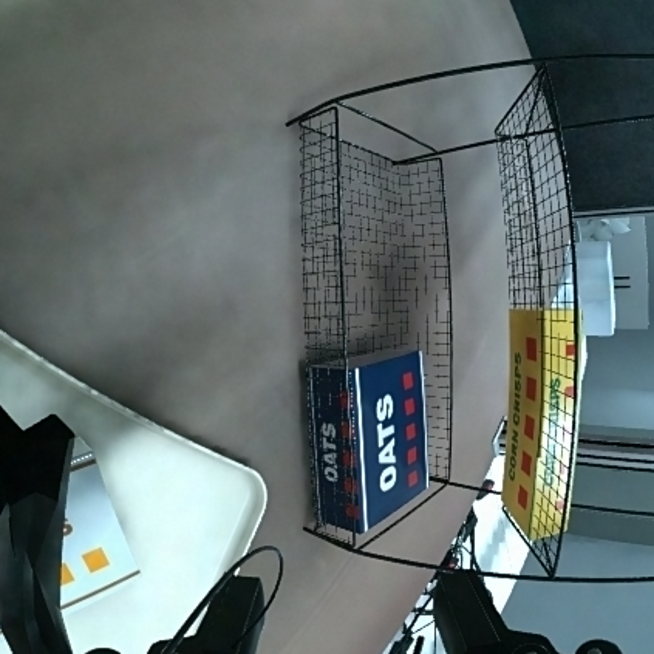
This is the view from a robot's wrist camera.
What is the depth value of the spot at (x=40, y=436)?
0.014 m
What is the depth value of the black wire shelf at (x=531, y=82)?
0.248 m
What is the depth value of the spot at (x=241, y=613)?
0.113 m
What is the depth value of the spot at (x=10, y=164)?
0.185 m
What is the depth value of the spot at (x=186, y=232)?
0.284 m
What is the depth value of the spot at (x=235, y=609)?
0.115 m
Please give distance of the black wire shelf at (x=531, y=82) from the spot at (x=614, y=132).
1.429 m
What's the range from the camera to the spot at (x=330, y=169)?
0.392 m
